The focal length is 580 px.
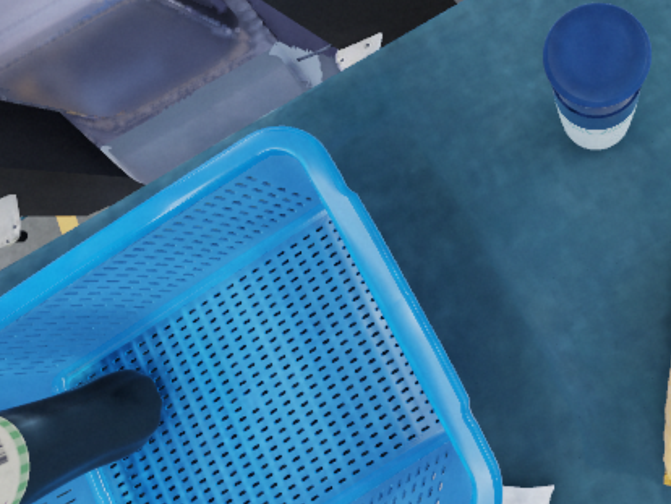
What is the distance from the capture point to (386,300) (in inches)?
13.73

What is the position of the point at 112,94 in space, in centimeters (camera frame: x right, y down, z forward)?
(-22.0, -17.5, 68.6)

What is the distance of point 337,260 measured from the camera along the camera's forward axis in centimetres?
47.0

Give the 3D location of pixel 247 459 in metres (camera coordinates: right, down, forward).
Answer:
(-0.051, 0.144, 0.508)

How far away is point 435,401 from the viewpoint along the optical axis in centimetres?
33.9

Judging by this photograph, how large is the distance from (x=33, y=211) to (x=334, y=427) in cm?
60.7

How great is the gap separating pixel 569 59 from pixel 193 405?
40.3cm

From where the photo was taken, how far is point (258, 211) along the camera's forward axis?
445mm

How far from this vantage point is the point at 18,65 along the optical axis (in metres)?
0.587

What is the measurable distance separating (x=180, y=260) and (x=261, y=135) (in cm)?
13.4

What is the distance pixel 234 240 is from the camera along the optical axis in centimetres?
47.3

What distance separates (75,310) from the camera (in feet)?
1.589

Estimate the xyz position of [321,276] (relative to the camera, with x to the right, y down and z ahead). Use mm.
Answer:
(-3, 14, 476)

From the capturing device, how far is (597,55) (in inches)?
8.77

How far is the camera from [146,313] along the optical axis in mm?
529
